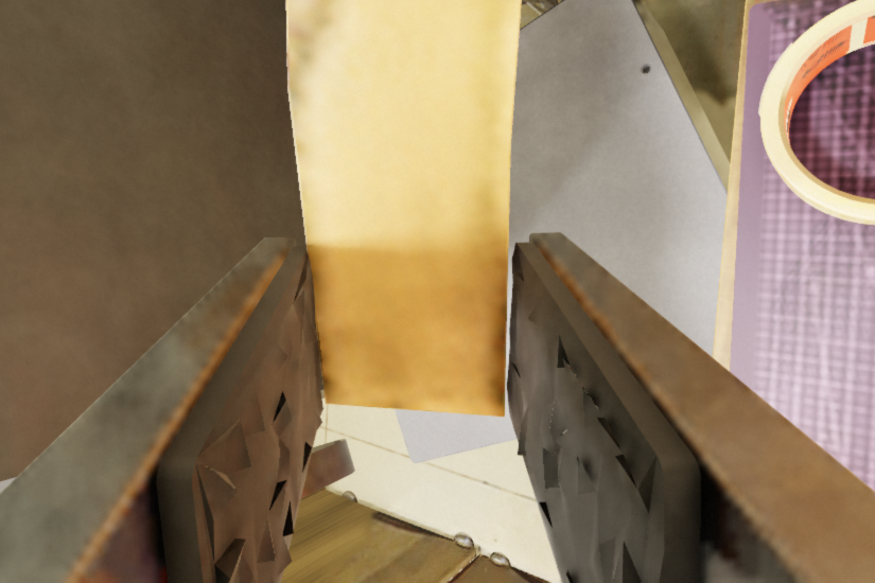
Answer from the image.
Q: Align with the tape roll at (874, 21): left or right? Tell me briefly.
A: Right, that's it.
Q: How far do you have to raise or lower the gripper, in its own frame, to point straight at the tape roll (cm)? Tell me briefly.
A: 5.2 cm up in the tool frame.
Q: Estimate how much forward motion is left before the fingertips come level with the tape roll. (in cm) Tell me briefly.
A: Still 19.9 cm.
